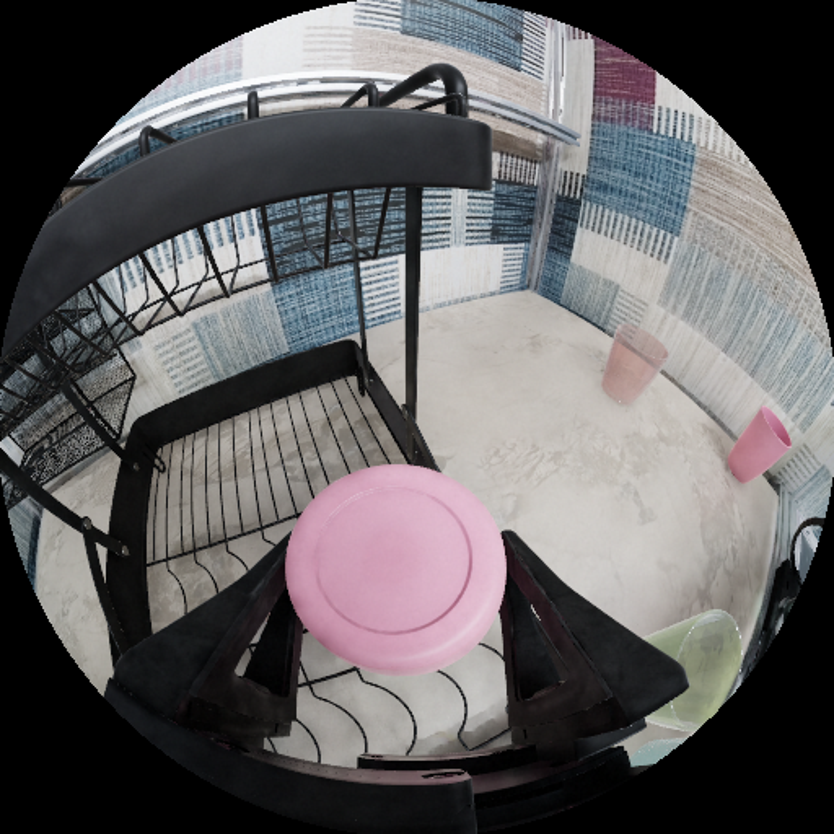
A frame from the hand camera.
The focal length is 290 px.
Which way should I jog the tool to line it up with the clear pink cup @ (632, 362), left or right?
right

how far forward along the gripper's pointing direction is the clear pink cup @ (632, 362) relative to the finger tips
approx. 21.6 centimetres

